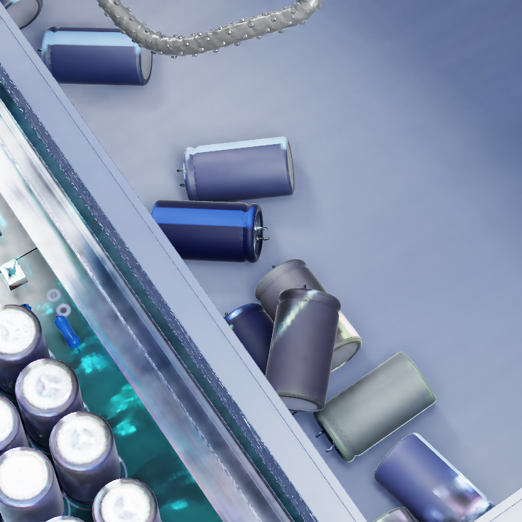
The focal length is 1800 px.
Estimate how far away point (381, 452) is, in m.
1.02
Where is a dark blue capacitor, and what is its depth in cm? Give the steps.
Pixel: (211, 229)
Endpoints: (208, 261), (211, 201)
Apparent size = sqrt((211 - 208)**2 + (261 - 201)**2) = 60 px
Real size ~ 3.5 cm
Depth = focal length * real size / apparent size = 1800 * 3.5 / 60 = 105.0 cm
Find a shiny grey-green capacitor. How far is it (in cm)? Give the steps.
Pixel: (351, 418)
Endpoints: (328, 439), (421, 373)
Apparent size = sqrt((421 - 328)**2 + (439 - 373)**2) = 114 px
Real size ~ 6.4 cm
Depth = focal length * real size / apparent size = 1800 * 6.4 / 114 = 101.1 cm
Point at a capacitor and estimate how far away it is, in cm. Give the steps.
Pixel: (94, 457)
Endpoints: (54, 465), (117, 450)
Apparent size = sqrt((117 - 54)**2 + (465 - 450)**2) = 65 px
Real size ~ 3.5 cm
Depth = focal length * real size / apparent size = 1800 * 3.5 / 65 = 96.9 cm
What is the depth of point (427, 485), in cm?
97.8
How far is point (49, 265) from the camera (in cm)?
109.9
